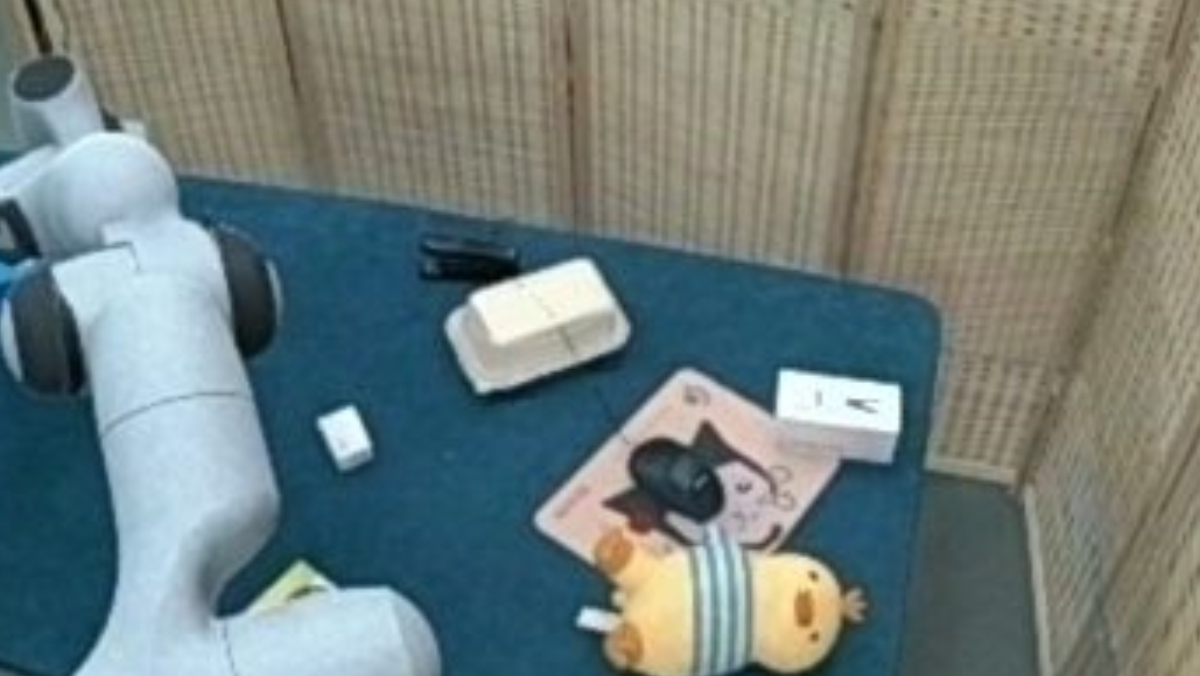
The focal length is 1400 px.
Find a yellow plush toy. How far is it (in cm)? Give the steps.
Position in the image: (725, 600)
Edge pixels: (612, 602), (853, 602)
Size in the image = 853 - 612 = 241 px
Real size ≈ 22.4 cm
Depth = focal length * real size / size in the image = 1400 * 22.4 / 241 = 130.1 cm
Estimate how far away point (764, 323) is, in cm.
157.2
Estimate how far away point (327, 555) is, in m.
1.367
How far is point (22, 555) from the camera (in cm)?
136.0
